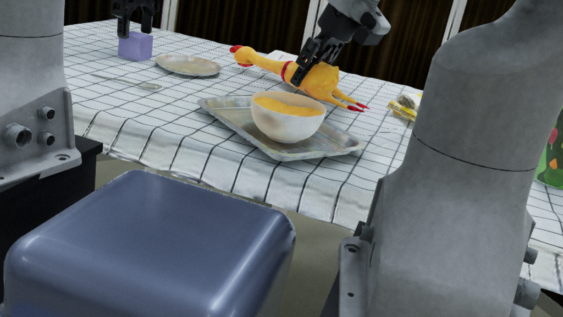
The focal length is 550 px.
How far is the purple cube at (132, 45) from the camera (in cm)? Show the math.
True size ≈ 6.9 cm
Opposite edges: (118, 44), (152, 47)
Apparent size = √((152 - 118)² + (47 - 44)²) = 34 px
Distance = focal length · true size / apparent size = 550 · 6.9 / 34 = 111.6 cm
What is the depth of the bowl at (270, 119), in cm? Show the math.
True size ≈ 10.3 cm
Opposite edges: (251, 111), (321, 123)
Apparent size = √((321 - 251)² + (123 - 111)²) = 71 px
Distance = focal length · true size / apparent size = 550 · 10.3 / 71 = 79.8 cm
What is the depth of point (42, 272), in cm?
42.2
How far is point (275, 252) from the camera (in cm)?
49.8
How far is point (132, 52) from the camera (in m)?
1.105
